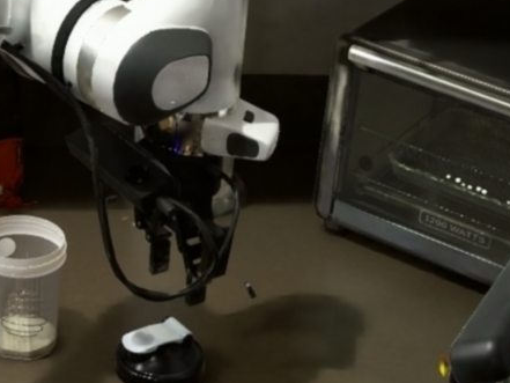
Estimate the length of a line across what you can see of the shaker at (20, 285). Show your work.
Real size ≈ 15.2 cm
Edges: (20, 215), (20, 358)
Size in pixels = 358 − 215 = 143 px
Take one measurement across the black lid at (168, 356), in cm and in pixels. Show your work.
Real size ≈ 9.7 cm
Edges: (119, 378), (198, 343)
Size in pixels = √((198 − 119)² + (378 − 343)²) = 86 px
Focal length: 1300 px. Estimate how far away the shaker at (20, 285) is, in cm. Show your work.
Depth = focal length × real size / size in pixels = 1300 × 15.2 / 143 = 138.2 cm
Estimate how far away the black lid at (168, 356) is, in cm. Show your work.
Depth = focal length × real size / size in pixels = 1300 × 9.7 / 86 = 146.6 cm
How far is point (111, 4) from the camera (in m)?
1.137
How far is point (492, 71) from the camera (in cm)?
152.6
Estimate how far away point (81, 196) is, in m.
1.689
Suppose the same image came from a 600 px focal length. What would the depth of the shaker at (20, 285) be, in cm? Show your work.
Depth = focal length × real size / size in pixels = 600 × 15.2 / 143 = 63.8 cm
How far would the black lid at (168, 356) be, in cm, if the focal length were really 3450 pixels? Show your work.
Depth = focal length × real size / size in pixels = 3450 × 9.7 / 86 = 389.1 cm
